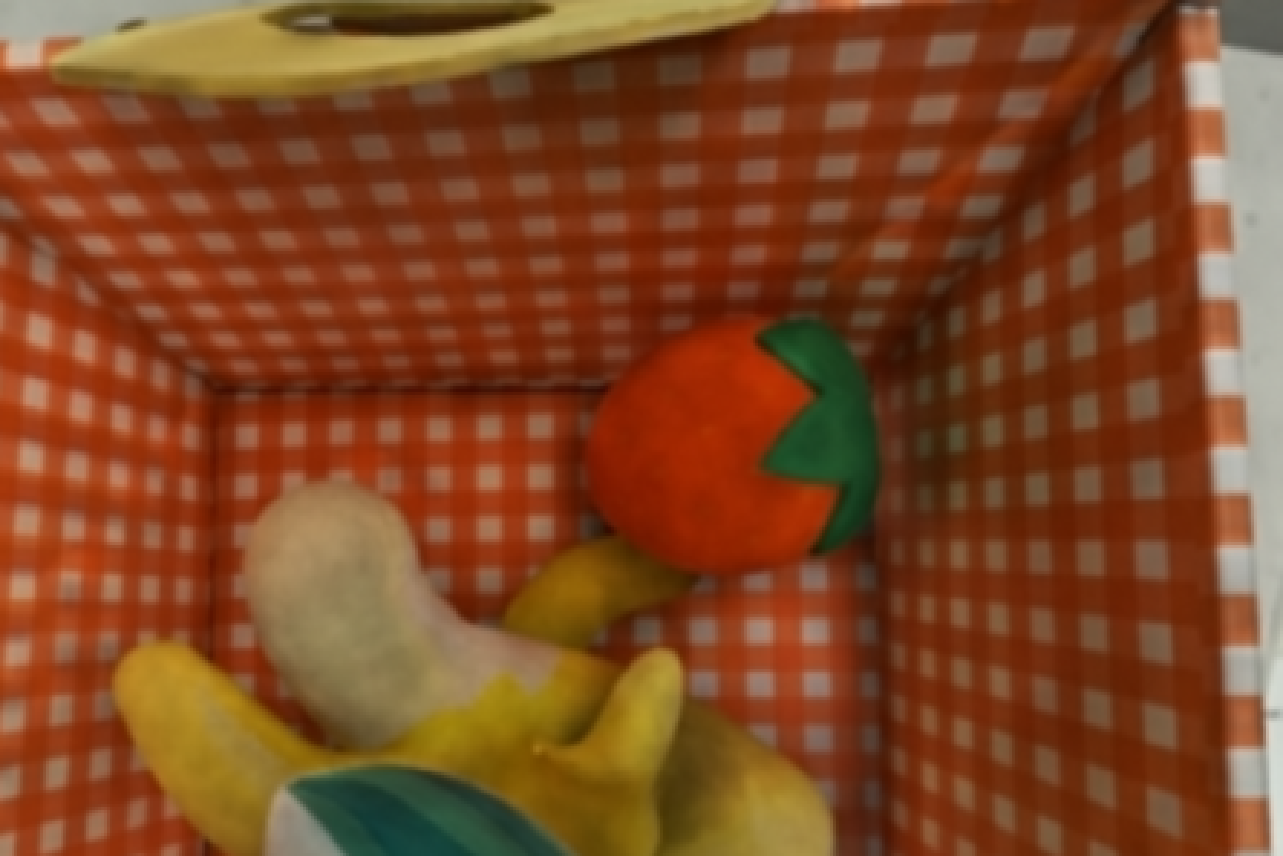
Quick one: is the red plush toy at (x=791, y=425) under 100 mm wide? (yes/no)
yes
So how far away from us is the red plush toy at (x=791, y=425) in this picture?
about 178 mm
